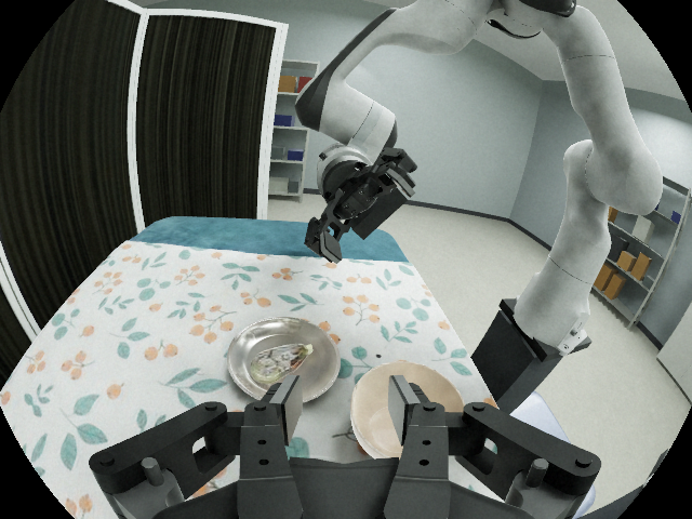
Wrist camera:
> Depth estimate for the spot at (314, 488), please.
1: 10.4 centimeters
2: 4.4 centimeters
3: 6.8 centimeters
2
> What's nearer the camera in this picture, the spot at (158, 122) or the spot at (357, 202)?
1: the spot at (158, 122)
2: the spot at (357, 202)
2
> what depth is the spot at (233, 134) at
1: 58.0 centimeters
2: 97.0 centimeters
2
> Measure how far the spot at (233, 134) and the spot at (314, 488) are from each other.
1: 263.5 centimeters
2: 120.7 centimeters
2
> Is the spot at (247, 23) nearer to the point the photo was taken from than the spot at (535, 285)?
1: No
2: Yes
1
> How distant is the spot at (535, 285) from the spot at (158, 122)?
1: 188.9 centimeters
2: 128.9 centimeters
2
> how far is the spot at (266, 72) from the spot at (247, 23) in real life
1: 41.4 centimeters
2: 17.2 centimeters
3: 26.7 centimeters
3
